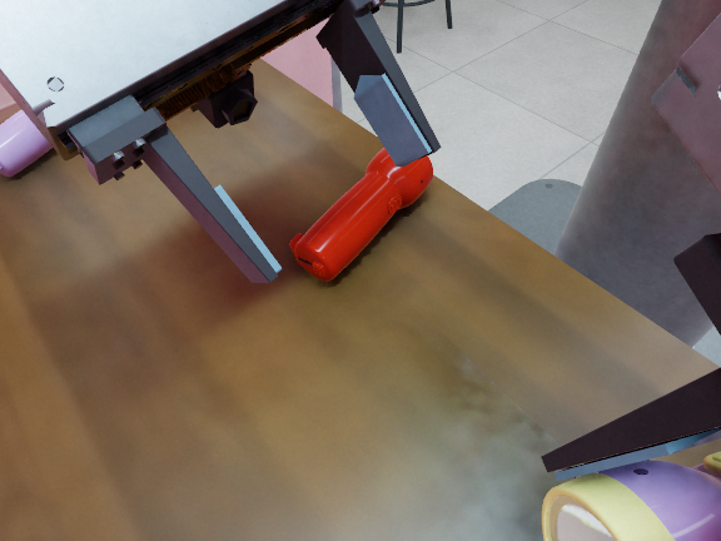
Seen from the camera, the surface at (237, 190) lies at a depth of 16 inches.
Seen from the camera, the red flashlight at (313, 249) lies at a depth of 12 inches.
Taking depth into account, the red flashlight at (313, 249) and the surface at (324, 501) are 6 inches apart.
The distance from the surface at (237, 190) to the surface at (117, 445) is 8 inches.
